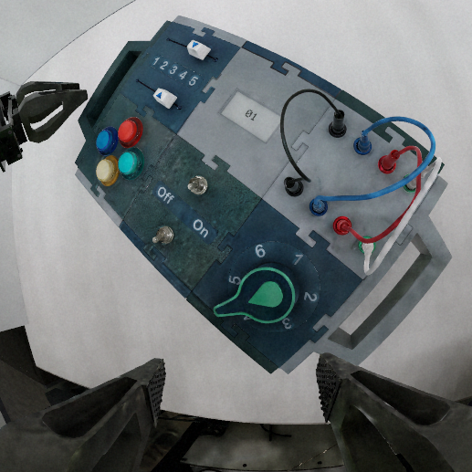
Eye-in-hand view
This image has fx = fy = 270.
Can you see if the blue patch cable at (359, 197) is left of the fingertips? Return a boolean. false
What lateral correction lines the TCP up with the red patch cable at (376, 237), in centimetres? 6.8 centimetres right
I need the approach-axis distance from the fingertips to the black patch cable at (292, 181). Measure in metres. 0.087 metres
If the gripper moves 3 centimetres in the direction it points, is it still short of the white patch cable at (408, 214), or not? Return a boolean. false
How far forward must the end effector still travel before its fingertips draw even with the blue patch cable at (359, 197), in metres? 0.031 metres
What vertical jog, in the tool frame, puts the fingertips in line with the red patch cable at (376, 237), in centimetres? 4.4 centimetres up
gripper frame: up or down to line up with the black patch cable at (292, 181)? up
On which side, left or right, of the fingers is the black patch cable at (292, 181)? right
